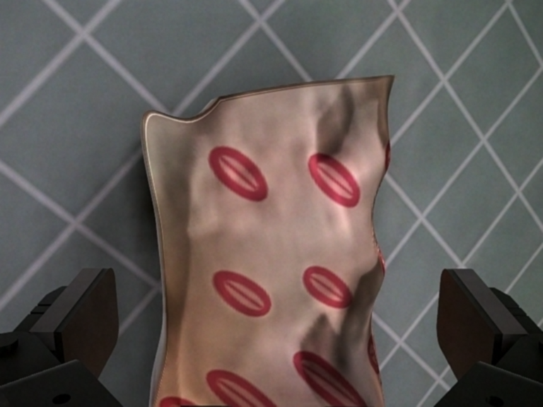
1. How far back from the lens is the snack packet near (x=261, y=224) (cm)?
17.8cm.
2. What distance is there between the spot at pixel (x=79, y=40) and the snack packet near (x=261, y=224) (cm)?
8.1cm.
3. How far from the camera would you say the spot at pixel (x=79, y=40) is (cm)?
17.8cm.
